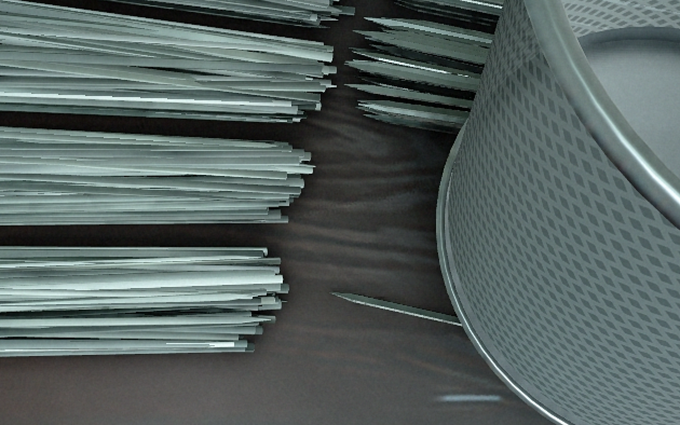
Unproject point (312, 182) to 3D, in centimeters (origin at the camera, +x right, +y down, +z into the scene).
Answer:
(-1.1, -1.2, 40.2)

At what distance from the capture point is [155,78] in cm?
39.8

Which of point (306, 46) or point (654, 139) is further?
point (306, 46)

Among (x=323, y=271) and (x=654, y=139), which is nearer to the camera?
(x=654, y=139)

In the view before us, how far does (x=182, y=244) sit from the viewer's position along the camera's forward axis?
1.290 feet

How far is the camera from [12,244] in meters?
0.392

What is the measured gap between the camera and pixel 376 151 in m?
0.407

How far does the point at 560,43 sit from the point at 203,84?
0.839ft

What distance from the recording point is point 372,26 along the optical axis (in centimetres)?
42.5

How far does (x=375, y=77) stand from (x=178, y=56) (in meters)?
0.084

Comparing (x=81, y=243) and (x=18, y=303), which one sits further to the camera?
(x=81, y=243)

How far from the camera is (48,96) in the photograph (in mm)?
398

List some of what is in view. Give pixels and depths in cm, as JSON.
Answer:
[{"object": "thin rod", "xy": [352, 297], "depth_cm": 38.4}]

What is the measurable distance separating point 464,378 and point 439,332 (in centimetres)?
2.0

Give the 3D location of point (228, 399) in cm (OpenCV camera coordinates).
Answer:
(-4.3, 7.3, 37.4)

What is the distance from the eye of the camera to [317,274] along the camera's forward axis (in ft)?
1.280

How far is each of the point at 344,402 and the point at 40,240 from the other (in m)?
0.140

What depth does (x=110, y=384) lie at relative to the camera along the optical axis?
375mm
